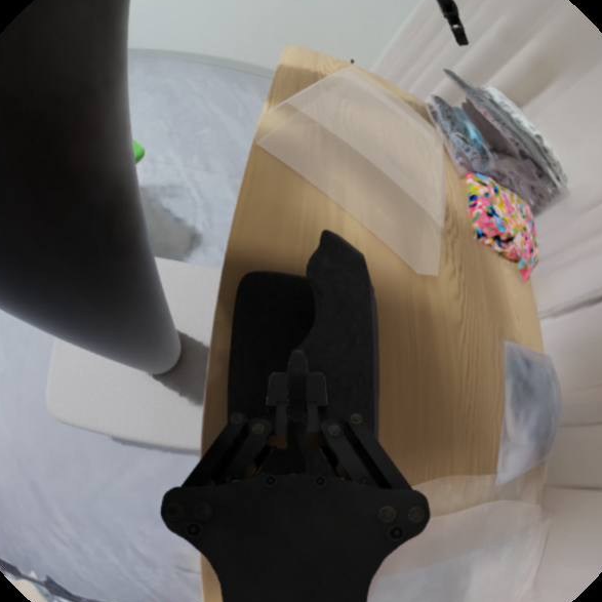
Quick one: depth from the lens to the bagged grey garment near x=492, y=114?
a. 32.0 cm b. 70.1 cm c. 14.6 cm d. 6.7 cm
a
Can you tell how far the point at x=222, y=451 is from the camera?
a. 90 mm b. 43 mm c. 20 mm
a
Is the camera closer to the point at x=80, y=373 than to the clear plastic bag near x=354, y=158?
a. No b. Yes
a
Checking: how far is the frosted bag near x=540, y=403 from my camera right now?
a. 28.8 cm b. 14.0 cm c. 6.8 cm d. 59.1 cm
a
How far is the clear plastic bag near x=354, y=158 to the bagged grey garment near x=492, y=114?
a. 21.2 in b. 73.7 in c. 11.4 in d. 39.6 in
c
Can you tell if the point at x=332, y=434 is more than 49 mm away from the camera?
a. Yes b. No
a
